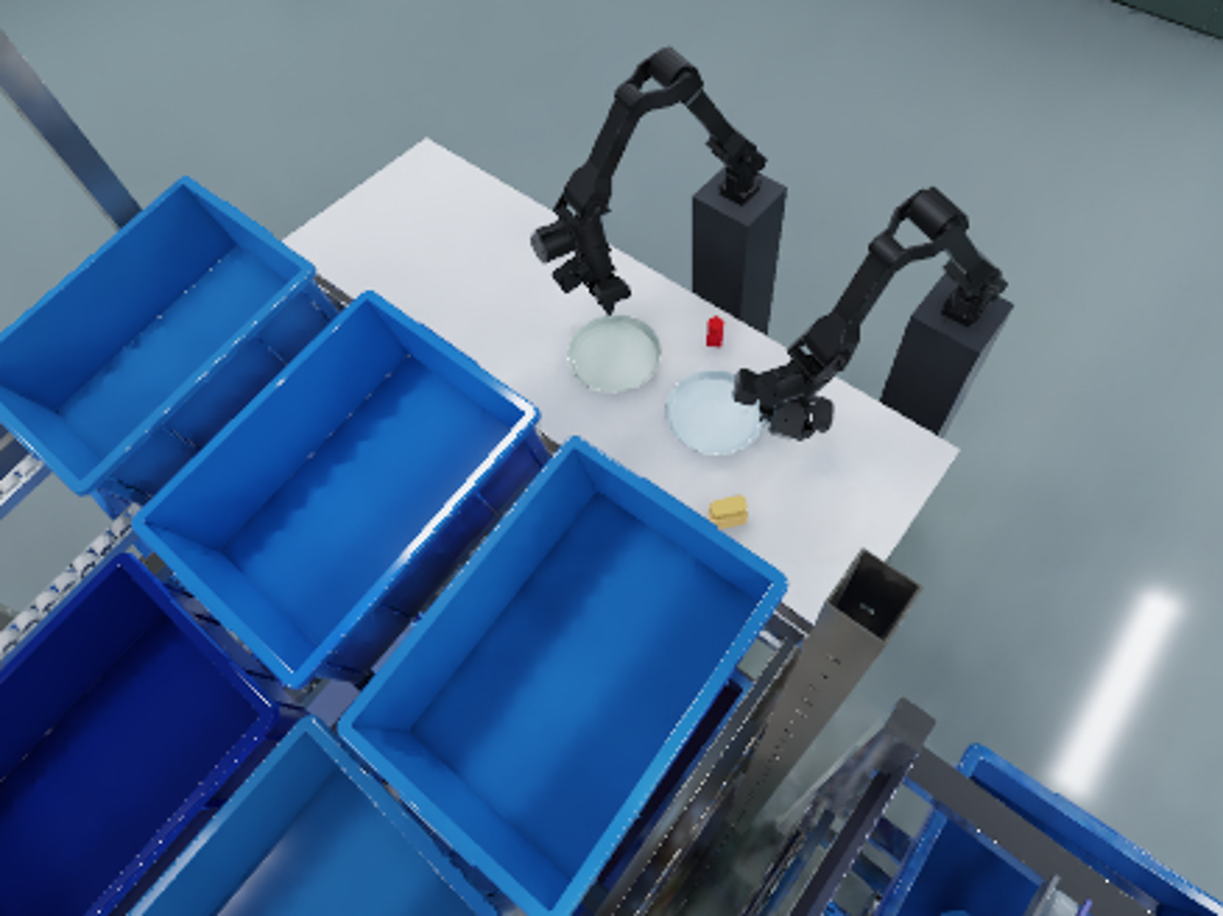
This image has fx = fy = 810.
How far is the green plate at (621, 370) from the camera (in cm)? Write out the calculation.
True size ≈ 18.4 cm
Edge pixels: (566, 354), (661, 354)
Size in pixels = 661 - 566 = 95 px
Distance from the camera = focal length × true size / size in pixels = 810 × 18.4 / 95 = 156.9 cm
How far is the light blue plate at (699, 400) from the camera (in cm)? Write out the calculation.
True size ≈ 17.7 cm
Edge pixels: (681, 382), (745, 446)
Size in pixels = √((745 - 681)² + (446 - 382)²) = 91 px
Distance from the camera = focal length × true size / size in pixels = 810 × 17.7 / 91 = 157.5 cm
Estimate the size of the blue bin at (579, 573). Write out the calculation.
True size ≈ 47.8 cm
Edge pixels: (441, 836), (684, 505)
Size in pixels = √((684 - 441)² + (836 - 505)²) = 411 px
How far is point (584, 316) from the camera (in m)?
1.639
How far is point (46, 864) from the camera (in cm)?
111.8
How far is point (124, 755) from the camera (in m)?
1.170
